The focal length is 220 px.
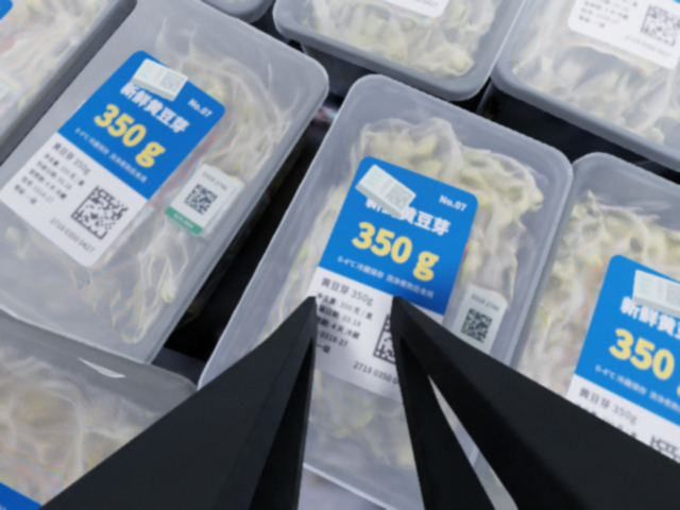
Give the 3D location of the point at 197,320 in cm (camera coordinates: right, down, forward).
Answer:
(-9.5, 4.3, 14.4)

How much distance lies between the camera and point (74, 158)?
4.11 inches

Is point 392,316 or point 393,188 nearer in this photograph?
point 392,316

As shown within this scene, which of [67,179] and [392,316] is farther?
[67,179]

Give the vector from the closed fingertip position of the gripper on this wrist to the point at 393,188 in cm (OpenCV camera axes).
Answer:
(2.0, -5.3, 1.8)

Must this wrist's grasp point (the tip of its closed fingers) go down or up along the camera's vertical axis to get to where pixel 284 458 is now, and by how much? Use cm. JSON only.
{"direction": "down", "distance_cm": 3.1}

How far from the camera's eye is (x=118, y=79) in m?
0.11

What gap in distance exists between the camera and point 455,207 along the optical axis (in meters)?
0.10

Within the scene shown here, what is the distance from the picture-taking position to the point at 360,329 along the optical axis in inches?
3.69

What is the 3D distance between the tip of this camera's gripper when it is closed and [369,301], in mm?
13

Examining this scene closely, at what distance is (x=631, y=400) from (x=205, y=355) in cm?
21.6

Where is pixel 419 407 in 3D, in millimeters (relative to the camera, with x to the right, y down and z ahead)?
(23, 44, 62)

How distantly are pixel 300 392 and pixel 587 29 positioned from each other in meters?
0.22

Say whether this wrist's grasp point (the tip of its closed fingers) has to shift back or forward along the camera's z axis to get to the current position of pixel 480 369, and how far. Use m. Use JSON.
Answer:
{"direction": "back", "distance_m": 0.046}

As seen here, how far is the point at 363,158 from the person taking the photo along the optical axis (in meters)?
0.11

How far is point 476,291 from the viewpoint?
98 millimetres

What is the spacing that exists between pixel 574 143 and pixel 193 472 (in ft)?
0.70

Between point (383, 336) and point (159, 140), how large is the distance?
14.1 centimetres

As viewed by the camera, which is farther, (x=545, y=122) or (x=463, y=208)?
(x=545, y=122)

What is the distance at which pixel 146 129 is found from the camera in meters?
0.11

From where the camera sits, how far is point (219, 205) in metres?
0.10

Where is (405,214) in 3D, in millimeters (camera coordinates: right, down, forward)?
(31, -19, 101)

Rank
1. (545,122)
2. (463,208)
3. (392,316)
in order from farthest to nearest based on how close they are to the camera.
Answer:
(545,122), (463,208), (392,316)

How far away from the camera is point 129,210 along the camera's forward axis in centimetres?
10.2

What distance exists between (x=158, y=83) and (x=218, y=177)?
0.06m

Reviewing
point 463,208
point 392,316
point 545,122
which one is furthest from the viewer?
point 545,122

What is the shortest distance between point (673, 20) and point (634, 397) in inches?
7.63
